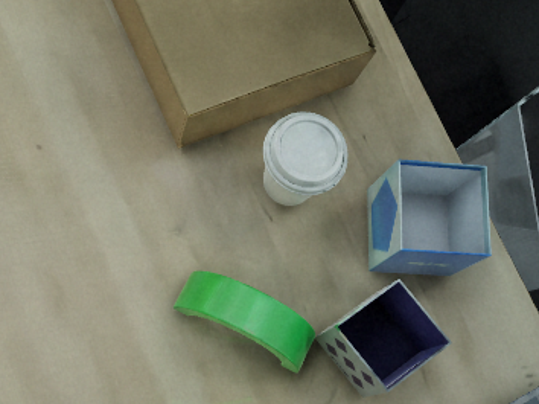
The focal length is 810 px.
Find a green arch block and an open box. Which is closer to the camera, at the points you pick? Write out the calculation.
Green arch block: at (256, 316), depth: about 75.3 cm
Open box: at (396, 336), depth: about 84.0 cm
Compare the depths: 75.3 < 84.0
Answer: green arch block
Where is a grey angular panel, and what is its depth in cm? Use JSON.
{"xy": [509, 195], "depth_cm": 145.2}
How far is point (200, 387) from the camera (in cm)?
80.3
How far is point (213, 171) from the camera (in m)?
0.854
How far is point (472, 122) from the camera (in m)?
1.902
